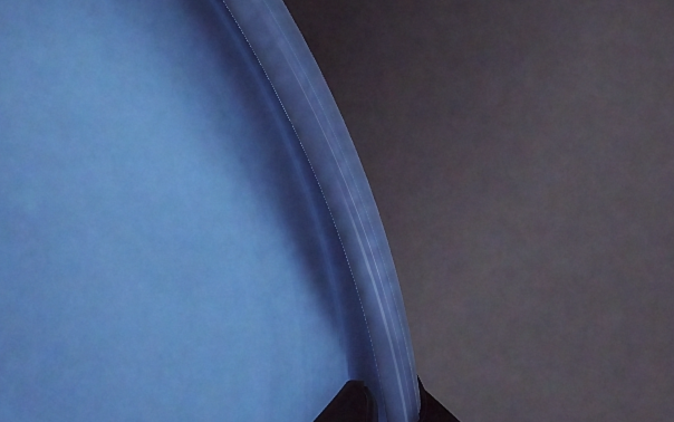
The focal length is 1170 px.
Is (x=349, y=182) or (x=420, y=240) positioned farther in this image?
(x=420, y=240)

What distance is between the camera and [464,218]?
0.730 feet

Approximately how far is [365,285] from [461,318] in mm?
127

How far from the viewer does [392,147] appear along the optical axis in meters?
0.222

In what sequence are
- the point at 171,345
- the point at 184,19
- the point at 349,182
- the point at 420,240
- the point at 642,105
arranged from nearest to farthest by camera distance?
the point at 349,182 < the point at 184,19 < the point at 171,345 < the point at 642,105 < the point at 420,240

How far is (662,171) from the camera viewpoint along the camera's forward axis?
20.5 cm

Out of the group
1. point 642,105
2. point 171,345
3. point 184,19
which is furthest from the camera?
point 642,105

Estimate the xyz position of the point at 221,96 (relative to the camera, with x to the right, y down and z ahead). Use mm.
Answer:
(-13, -13, 131)

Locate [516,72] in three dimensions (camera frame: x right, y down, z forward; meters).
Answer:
(0.032, -0.025, 0.208)

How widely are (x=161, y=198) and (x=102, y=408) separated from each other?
35mm

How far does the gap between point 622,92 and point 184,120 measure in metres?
0.095

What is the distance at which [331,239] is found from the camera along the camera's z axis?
4.99 inches

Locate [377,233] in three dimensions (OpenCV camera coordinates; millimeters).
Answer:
(4, 2, 108)

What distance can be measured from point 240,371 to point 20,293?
0.032 metres

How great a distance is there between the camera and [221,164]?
5.36 inches

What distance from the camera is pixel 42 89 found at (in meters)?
0.142

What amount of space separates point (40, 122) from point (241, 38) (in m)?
0.035

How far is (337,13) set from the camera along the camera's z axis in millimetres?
216

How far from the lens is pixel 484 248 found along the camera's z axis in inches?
8.79

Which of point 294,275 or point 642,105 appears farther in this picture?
point 642,105

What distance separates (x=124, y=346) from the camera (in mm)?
153

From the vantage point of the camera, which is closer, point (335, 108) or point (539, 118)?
point (335, 108)
